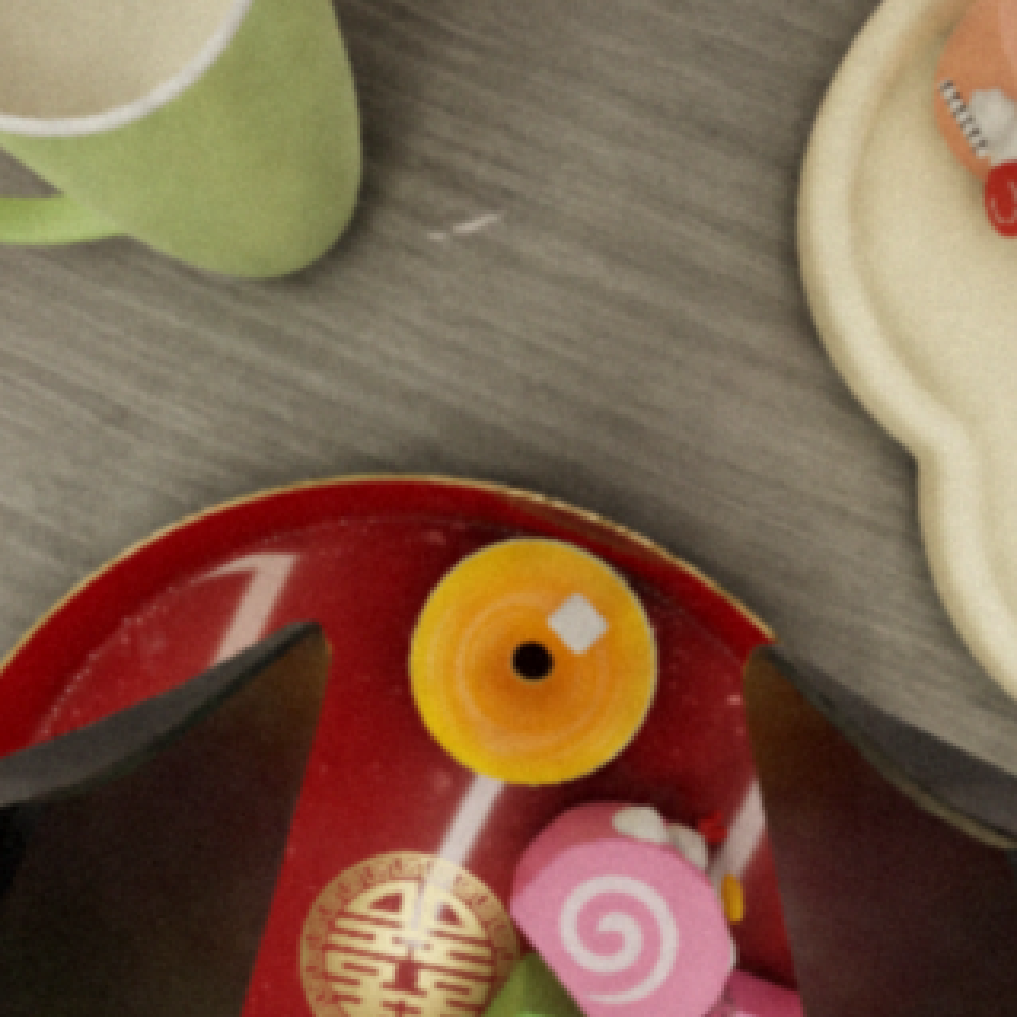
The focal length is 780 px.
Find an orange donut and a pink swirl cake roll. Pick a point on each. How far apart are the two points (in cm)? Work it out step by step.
Orange donut: pixel (514, 741), depth: about 20.8 cm
Pink swirl cake roll: pixel (626, 907), depth: about 20.8 cm
Offset in the image plane: about 5.3 cm
Depth offset = 20.8 - 20.8 = 0.0 cm
Total distance = sqrt(offset in the image plane^2 + depth offset^2) = sqrt(5.3^2 + 0.0^2) = 5.3 cm
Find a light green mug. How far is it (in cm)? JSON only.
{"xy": [199, 157], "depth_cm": 16.2}
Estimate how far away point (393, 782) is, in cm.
24.7
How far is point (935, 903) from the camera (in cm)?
7.8
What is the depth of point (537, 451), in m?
0.243
